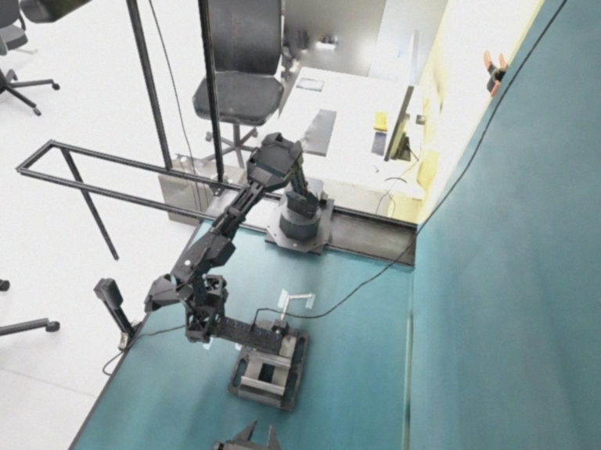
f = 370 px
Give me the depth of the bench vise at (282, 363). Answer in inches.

About 34 inches

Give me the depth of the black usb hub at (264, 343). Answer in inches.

About 34 inches

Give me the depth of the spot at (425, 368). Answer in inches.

About 35 inches

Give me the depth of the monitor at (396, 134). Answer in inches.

About 54 inches

